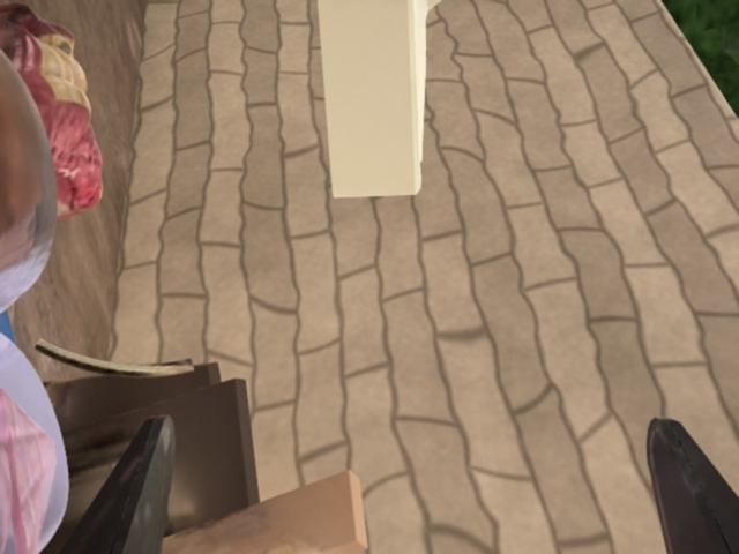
Operator: Is point [57, 72] nearer to the camera than the cream box near [372, 53], or the other way round?
Options: the cream box near [372, 53] | point [57, 72]
Robot: the cream box near [372, 53]
Operator: Of point [15, 287] and point [701, 503], which one is farther from the camera?
Options: point [15, 287] | point [701, 503]
Robot: point [15, 287]
Operator: Say the depth of point [43, 541].
Options: 4.0 cm | 7.3 cm | 24.2 cm | 13.3 cm
Robot: 24.2 cm
Operator: how much further is point [17, 528] than point [166, 440] from the cam
Options: 2.4 cm | 1.5 cm | 6.2 cm | 3.9 cm
Robot: 6.2 cm
Operator: Where along the depth axis is point [13, 394], counting from the camera?
Options: 47.8 cm | 24.4 cm
Robot: 24.4 cm
